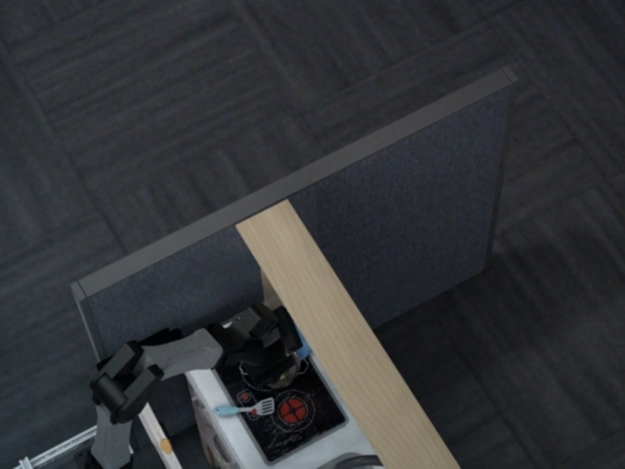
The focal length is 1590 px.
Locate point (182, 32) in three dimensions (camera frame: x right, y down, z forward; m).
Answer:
(-0.370, -0.576, 4.541)

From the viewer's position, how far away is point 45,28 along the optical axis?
14.957 feet

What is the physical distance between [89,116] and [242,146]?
43.8cm

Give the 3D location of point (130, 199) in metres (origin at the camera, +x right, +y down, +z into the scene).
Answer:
(-0.489, -0.095, 4.289)

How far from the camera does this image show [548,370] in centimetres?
402.4

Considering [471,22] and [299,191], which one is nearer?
[299,191]

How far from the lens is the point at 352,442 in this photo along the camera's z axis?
3269 millimetres

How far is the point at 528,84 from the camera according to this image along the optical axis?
14.526ft

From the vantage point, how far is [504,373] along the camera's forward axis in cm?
402.3

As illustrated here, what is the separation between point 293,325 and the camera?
3.159 meters

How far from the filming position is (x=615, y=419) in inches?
155.77

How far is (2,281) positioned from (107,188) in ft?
1.243

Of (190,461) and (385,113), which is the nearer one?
(190,461)

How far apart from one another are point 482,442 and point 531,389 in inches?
7.43

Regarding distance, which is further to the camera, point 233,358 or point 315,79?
point 315,79

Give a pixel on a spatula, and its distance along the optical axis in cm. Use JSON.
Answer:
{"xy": [223, 409], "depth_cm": 329.4}

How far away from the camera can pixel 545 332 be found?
4072 millimetres

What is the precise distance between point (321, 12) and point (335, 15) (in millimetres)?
43
